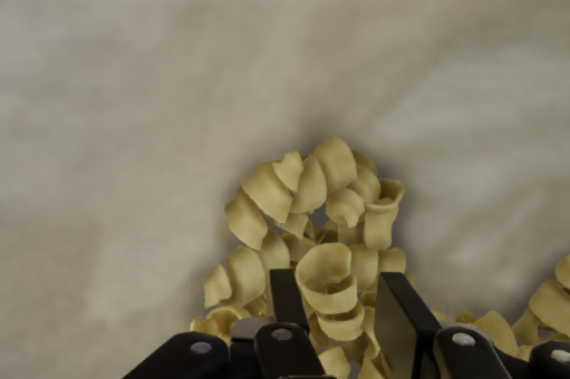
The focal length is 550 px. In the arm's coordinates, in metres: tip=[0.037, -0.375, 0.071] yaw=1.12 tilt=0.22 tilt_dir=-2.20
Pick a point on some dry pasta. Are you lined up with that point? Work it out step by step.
Dry pasta: pixel (344, 330)
Going straight down, the gripper lands at: (337, 260)
Gap right in the image ≈ 0.004 m
Gap up in the image ≈ -0.024 m
Image right, in the arm's axes = (cos(yaw), sin(yaw)) = (cos(1.12), sin(1.12)) = (0.436, 0.900)
Image up, in the arm's axes = (-sin(yaw), cos(yaw)) = (-0.900, 0.436)
Move = gap right × image right + gap up × image up = 0.004 × (0.436, 0.900) + (-0.024) × (-0.900, 0.436) = (0.023, -0.007) m
Target = tip + move = (0.037, -0.375) + (0.023, -0.007) = (0.060, -0.382) m
Length of the move = √(0.023² + (-0.007)²) = 0.024 m
Lined up (within 0.02 m)? 0.024 ≥ 0.02, so no
